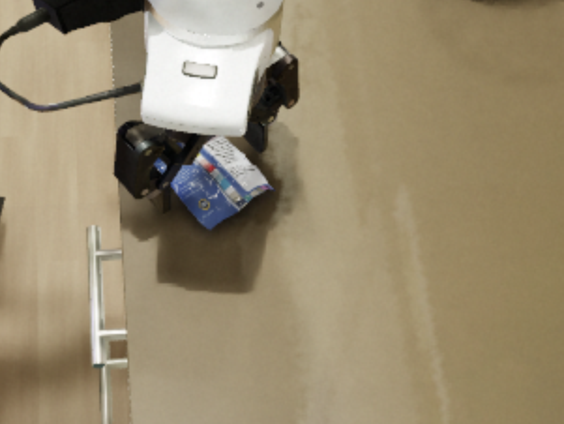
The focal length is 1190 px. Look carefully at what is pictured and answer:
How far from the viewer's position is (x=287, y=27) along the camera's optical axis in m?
1.014

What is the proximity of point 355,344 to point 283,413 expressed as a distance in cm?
7.5

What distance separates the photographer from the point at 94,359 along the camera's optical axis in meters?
0.968

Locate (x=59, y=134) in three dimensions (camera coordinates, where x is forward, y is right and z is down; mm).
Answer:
(2032, -376, -132)

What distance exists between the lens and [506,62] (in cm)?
101.6

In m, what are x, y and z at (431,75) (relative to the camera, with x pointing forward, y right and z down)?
(1.001, 0.127, -0.115)

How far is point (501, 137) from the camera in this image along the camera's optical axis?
0.974 metres

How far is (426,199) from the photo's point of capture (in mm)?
936

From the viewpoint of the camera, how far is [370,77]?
3.262 feet

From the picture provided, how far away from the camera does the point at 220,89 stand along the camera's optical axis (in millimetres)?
719

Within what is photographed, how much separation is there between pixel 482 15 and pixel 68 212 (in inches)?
41.97

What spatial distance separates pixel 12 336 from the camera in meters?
1.834

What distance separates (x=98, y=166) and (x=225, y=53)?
131.0 centimetres
